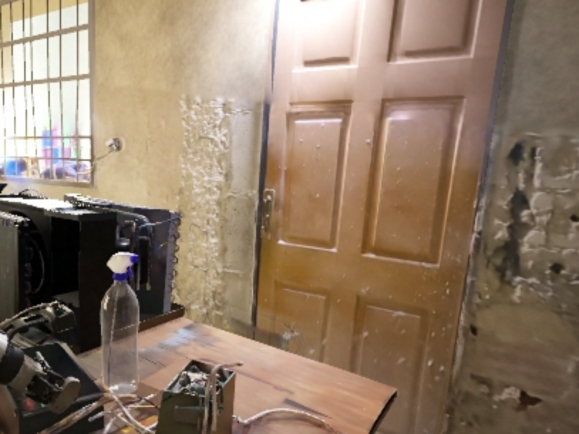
Estimate the true distance between the surface at (160, 261) and the brown door near (363, 201). Use a full sentence. The 3D distance between the surface at (160, 261) and the brown door near (363, 201) comes to 0.93 m.
Camera distance of the surface at (290, 208)? Use a full sentence. The surface at (290, 208) lies at roughly 2.02 m from the camera.
Identify the one closer to the camera: the clear spray bottle near (125, 355) or the surface at (152, 167). Use a full sentence. Comparing how far the clear spray bottle near (125, 355) and the surface at (152, 167) are from the camera, the nearer is the clear spray bottle near (125, 355).
I'd like the distance from the camera to the brown door near (363, 201). Use a full sentence. In camera coordinates, the brown door near (363, 201) has a depth of 1.89 m.
Range to the surface at (275, 235)? Use a full sentence. The estimated depth of the surface at (275, 235) from the camera is 2.05 m.
What's the spatial distance between the clear spray bottle near (125, 355) and the surface at (290, 208)? Use a full sentence. As the crow flies, the clear spray bottle near (125, 355) to the surface at (290, 208) is 1.28 m.
Can you tell if the surface at (292, 278) is closer to the camera than the surface at (160, 261)? (Y/N) N.
Estimate how far the surface at (275, 235) lies from the surface at (152, 167) in the physical scene. Use a full sentence. The surface at (152, 167) and the surface at (275, 235) are 0.84 m apart.
